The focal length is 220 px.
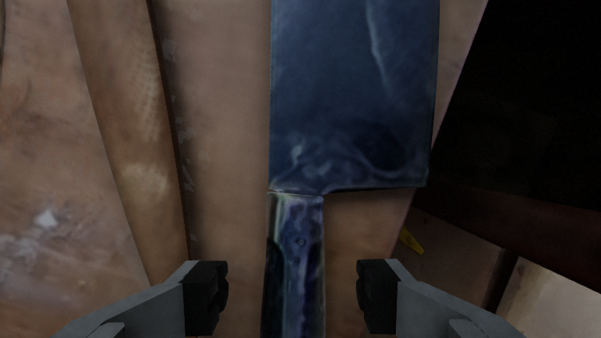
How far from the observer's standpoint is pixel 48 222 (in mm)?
111

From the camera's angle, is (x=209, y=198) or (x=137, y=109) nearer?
(x=137, y=109)

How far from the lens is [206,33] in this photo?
0.341 ft

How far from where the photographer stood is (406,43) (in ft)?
0.332

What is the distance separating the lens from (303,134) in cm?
10.2

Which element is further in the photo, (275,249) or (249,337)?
(249,337)

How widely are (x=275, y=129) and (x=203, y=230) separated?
6.3cm

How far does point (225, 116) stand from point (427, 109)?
0.313 ft

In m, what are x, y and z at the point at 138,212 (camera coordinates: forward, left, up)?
(0.085, 0.062, -0.017)

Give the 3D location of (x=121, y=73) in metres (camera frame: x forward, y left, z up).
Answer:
(0.080, 0.064, 0.034)

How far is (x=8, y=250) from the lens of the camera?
112 millimetres

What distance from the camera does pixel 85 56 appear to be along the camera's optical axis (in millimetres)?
79

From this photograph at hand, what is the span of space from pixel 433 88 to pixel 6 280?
23.1 cm

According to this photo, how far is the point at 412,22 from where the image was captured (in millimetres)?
101

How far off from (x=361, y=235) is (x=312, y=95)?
7.3cm

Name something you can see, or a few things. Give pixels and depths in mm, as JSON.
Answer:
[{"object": "yellow scrap", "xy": [407, 240], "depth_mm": 915}, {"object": "cleaver", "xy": [344, 100], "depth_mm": 102}]

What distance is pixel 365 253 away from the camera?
0.115 metres
